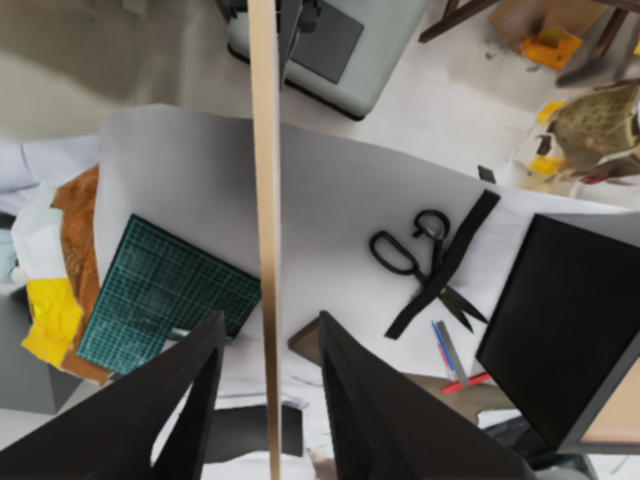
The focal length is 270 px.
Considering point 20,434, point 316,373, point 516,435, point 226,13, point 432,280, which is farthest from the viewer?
point 20,434

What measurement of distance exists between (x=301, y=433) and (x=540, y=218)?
0.487 metres

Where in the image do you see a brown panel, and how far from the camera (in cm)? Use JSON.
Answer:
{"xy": [270, 128], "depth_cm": 8.6}

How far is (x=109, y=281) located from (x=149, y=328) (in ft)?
0.325

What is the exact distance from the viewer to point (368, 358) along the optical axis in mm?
74

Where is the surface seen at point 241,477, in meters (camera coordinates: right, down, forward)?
(-0.181, 0.515, 0.549)

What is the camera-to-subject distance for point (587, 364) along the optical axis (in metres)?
0.351

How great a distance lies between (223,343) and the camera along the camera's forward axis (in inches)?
4.18

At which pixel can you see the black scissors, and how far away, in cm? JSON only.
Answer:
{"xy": [444, 230], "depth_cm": 40.2}

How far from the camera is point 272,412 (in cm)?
14.4

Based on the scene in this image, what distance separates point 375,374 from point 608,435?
1.750ft

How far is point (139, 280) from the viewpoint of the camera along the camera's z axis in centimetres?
36.1

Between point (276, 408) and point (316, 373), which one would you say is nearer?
point (276, 408)

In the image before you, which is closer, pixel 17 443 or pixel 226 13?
pixel 17 443

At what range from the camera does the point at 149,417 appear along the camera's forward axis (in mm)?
49

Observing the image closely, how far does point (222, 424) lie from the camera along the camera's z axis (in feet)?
1.405

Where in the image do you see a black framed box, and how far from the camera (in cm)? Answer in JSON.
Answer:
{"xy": [569, 300], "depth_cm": 37.3}

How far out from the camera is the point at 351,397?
0.229 feet

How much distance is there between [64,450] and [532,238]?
0.502 m

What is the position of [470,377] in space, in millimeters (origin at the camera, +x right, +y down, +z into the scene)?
(260, 254, 540)
